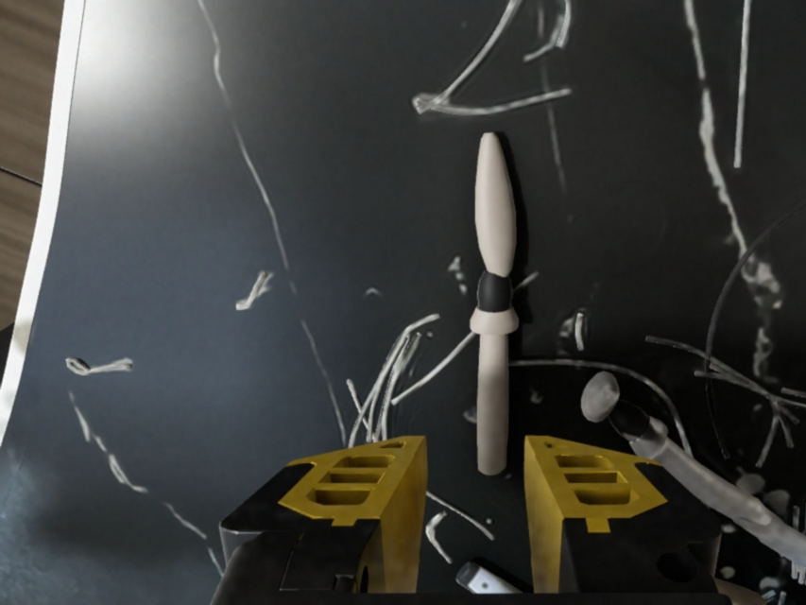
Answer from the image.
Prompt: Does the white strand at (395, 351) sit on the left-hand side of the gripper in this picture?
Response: Yes

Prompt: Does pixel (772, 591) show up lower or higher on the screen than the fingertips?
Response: Lower

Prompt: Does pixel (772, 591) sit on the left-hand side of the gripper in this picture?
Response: No

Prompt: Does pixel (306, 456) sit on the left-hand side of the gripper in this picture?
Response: Yes

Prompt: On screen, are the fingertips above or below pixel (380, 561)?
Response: Above

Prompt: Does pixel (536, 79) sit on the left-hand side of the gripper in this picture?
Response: No

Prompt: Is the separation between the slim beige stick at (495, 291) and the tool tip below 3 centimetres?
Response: No

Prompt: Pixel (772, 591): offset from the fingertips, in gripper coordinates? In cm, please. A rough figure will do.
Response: Right: 10 centimetres, down: 7 centimetres and forward: 3 centimetres

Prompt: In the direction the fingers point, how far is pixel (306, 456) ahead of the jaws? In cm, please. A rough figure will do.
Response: 3 centimetres

